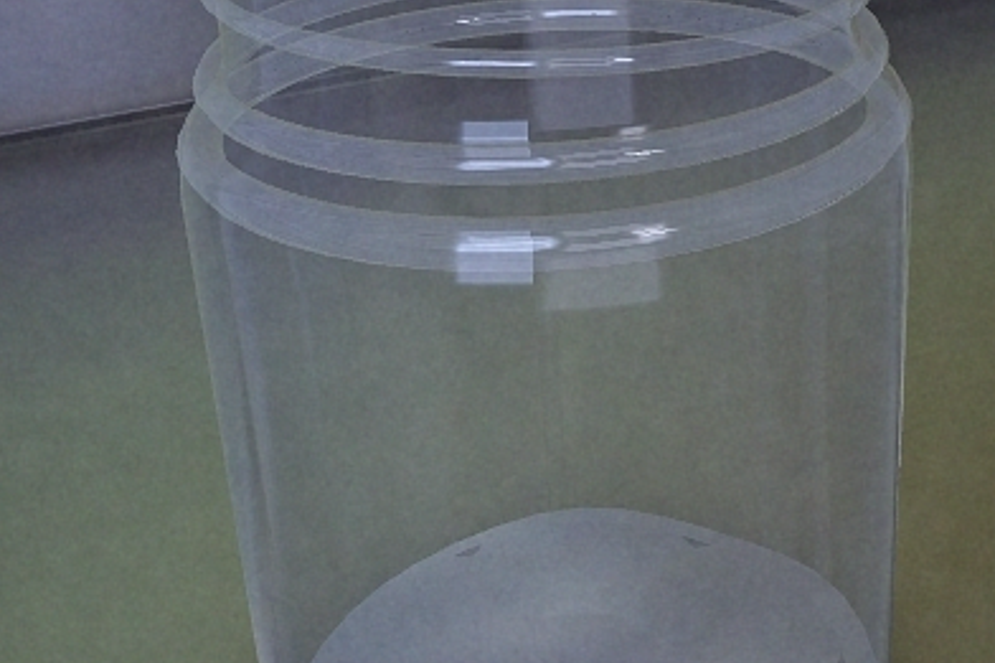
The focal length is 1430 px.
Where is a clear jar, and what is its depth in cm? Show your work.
Location: (534, 529)
Edge pixels: (200, 321), (905, 321)
Apparent span = 905 - 200 = 705 px
Real span ≈ 4.8 cm
Depth = focal length × real span / apparent span = 1430 × 4.8 / 705 = 9.7 cm
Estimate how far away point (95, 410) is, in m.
0.210
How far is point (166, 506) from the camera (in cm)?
18.6
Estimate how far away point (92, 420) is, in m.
0.207
